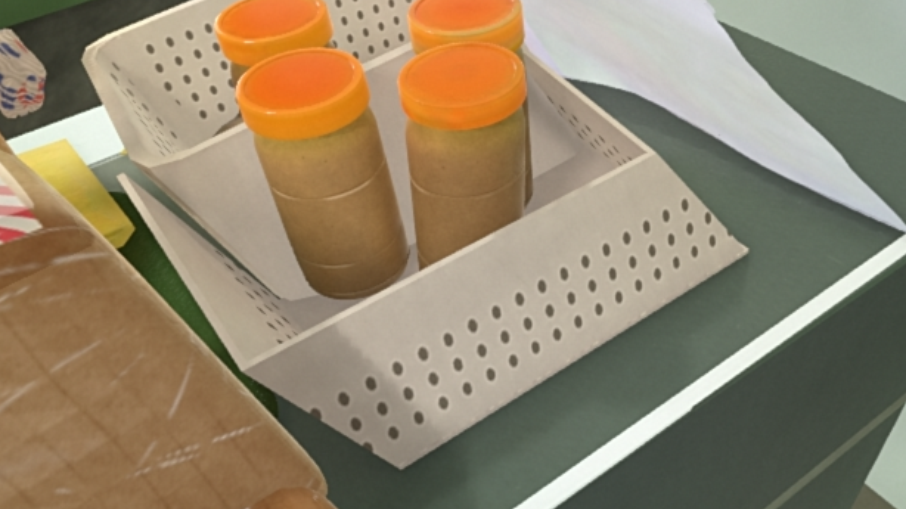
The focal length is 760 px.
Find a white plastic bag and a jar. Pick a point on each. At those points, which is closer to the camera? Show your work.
White plastic bag: at (617, 3), depth ≈ 63.3 cm
Jar: at (312, 157), depth ≈ 38.7 cm
Comparison: 38.7 < 63.3
Closer to the camera: jar
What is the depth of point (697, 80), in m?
0.574
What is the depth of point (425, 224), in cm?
41.7
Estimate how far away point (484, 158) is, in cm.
37.9
